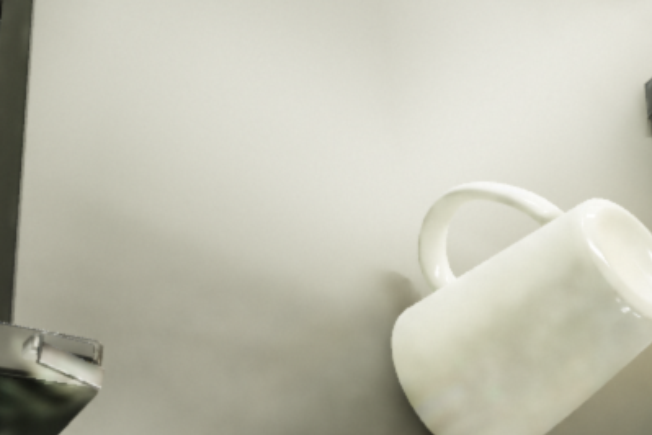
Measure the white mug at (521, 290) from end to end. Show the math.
Physical size ≈ 11.8 cm
Edge pixels: (405, 392), (618, 206)
Size in the image = √((618 − 405)² + (392 − 206)²) = 283 px
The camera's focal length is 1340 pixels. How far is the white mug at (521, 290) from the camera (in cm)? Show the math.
Depth = focal length × physical size ÷ size in the image = 1340 × 11.8 ÷ 283 = 55.9 cm
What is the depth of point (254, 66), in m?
0.63
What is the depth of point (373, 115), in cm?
67.9
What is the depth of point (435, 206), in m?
0.60
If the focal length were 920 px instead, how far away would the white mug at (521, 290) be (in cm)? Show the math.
Depth = focal length × physical size ÷ size in the image = 920 × 11.8 ÷ 283 = 38.4 cm
